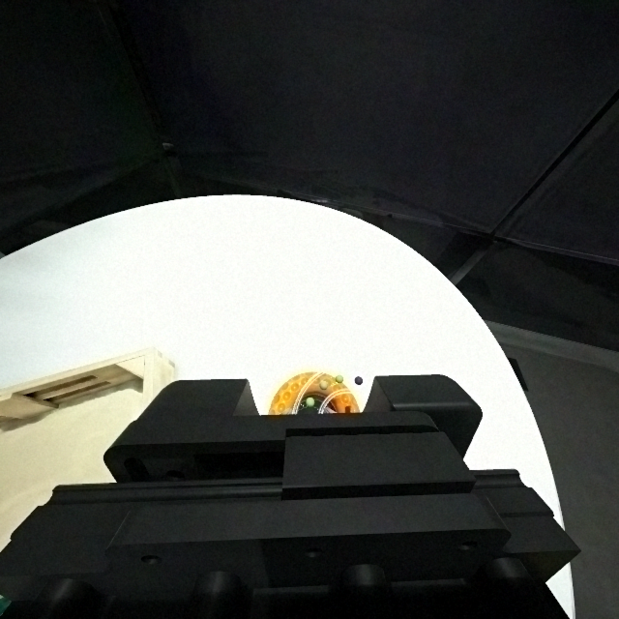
1. What's the camera's distance to the spot at (80, 231)?
44 cm
2. Report the depth value at the spot at (376, 286).
40 cm
3. The spot at (47, 384) and the spot at (15, 274): which of them is farther from the lens?
the spot at (15, 274)
4. Any idea how far the spot at (15, 274) is from the spot at (376, 286)?
65 cm
5. Nearer to camera: the spot at (430, 371), or the spot at (193, 289)?
the spot at (430, 371)
6. Let me know whether the spot at (524, 428) is farther from the camera than 11 cm. (yes/no)
yes
7. Estimate the true distance between the spot at (193, 289) and the spot at (80, 231).
33 cm
